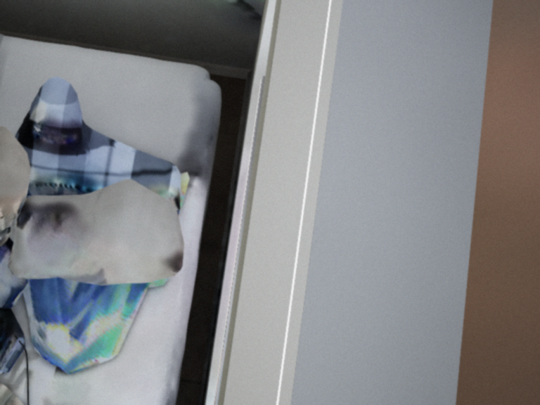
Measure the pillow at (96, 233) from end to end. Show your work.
Actual span ≈ 44.3 cm
Edge pixels: (14, 238), (180, 228)
Span in pixels = sqrt((180 - 14)^2 + (238 - 228)^2) = 166 px
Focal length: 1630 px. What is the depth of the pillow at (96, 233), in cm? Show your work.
Distance = focal length * actual span / span in pixels = 1630 * 44.3 / 166 = 435.0 cm
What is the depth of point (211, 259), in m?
5.253
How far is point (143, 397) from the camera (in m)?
4.439
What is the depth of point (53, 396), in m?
4.417
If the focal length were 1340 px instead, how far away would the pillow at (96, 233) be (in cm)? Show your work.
Distance = focal length * actual span / span in pixels = 1340 * 44.3 / 166 = 357.6 cm
